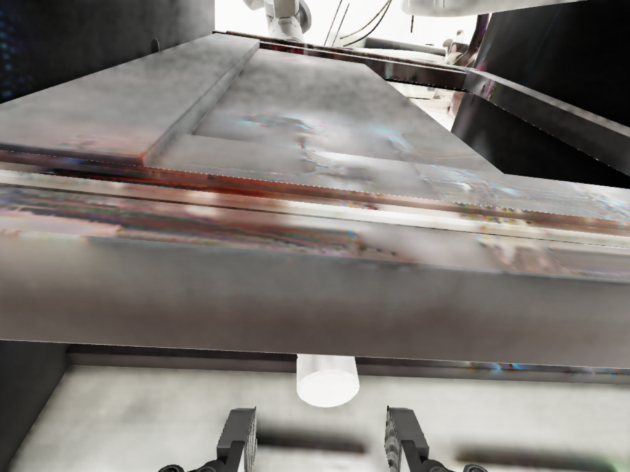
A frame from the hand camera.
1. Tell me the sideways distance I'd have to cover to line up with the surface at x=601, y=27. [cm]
23 centimeters right.
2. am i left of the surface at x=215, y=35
No.
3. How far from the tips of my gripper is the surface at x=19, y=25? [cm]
17 centimeters.
